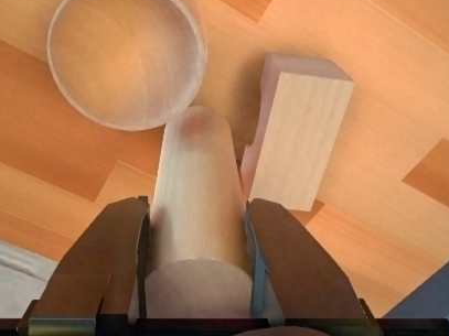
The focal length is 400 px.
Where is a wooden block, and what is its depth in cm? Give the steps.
Position in the image: (292, 162)
Edge pixels: (258, 123), (335, 141)
Apparent size = √((335 - 258)² + (141 - 123)²) = 79 px
Physical size ≈ 3.1 cm
Distance = focal length × physical size / apparent size = 400 × 3.1 / 79 = 15.7 cm
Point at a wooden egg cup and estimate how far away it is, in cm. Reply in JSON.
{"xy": [104, 68], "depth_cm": 13.4}
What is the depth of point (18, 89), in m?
0.180
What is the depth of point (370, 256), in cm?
22.9
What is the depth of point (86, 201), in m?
0.210
